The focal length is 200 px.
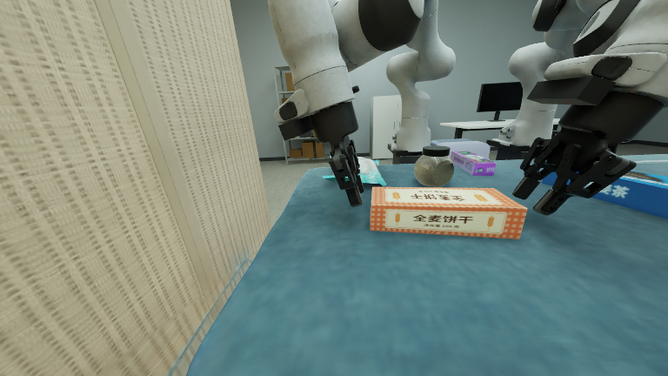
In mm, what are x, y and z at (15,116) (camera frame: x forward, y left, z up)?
(313, 491, 110)

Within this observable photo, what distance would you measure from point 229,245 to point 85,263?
1.446 feet

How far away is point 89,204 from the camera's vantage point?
0.397 meters

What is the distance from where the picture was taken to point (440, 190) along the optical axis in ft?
1.240

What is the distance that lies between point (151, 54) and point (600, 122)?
885 mm

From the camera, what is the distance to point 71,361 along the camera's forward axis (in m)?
0.372

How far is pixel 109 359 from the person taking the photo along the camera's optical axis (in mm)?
427

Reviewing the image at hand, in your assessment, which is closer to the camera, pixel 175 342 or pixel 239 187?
pixel 175 342

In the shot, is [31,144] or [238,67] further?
[238,67]

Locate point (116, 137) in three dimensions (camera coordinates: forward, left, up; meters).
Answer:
(0.442, 0.475, 0.111)

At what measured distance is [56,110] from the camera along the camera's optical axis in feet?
1.164

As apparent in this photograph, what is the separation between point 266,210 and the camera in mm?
1143

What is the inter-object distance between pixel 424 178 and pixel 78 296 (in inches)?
30.07

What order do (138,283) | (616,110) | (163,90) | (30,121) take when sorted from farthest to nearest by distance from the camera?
(163,90), (138,283), (30,121), (616,110)

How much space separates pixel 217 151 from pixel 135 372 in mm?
634

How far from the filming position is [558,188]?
29.1 cm

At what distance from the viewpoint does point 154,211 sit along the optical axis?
0.523 m
